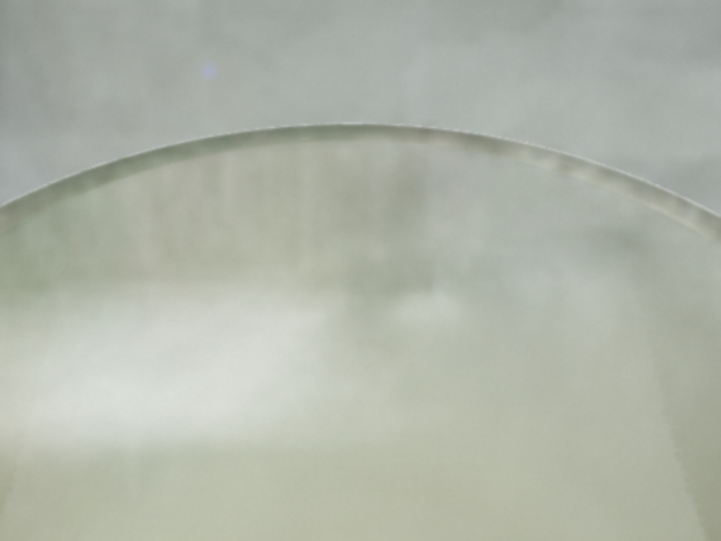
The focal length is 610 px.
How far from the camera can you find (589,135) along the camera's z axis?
17.4 cm

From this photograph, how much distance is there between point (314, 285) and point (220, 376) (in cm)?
1.7

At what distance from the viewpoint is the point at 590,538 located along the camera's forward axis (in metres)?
0.072

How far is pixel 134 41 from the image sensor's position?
0.548ft

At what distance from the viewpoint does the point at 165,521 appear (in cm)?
8.0

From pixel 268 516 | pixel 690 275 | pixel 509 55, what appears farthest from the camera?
pixel 509 55

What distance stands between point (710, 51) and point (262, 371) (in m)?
0.146

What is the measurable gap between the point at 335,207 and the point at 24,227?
3.1 cm

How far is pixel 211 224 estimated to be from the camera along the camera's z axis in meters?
0.066

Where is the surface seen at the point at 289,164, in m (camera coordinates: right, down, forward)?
(-0.008, -0.011, 0.065)

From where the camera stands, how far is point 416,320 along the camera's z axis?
7.6 cm

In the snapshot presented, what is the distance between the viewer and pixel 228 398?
3.11 inches

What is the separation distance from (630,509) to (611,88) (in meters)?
0.131

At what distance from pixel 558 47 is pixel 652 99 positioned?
1.21 inches

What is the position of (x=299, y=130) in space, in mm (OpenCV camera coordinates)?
(-6, -15, 64)

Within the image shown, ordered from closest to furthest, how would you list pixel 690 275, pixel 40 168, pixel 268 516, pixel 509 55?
pixel 690 275 < pixel 268 516 < pixel 509 55 < pixel 40 168

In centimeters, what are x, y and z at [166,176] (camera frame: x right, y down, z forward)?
(-1.9, -0.9, 6.1)

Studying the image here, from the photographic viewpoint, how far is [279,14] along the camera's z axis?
0.160 m

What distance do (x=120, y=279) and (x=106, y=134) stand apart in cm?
14.1

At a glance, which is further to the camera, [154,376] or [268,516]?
[268,516]

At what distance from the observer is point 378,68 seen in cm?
16.7

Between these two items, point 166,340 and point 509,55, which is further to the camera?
point 509,55
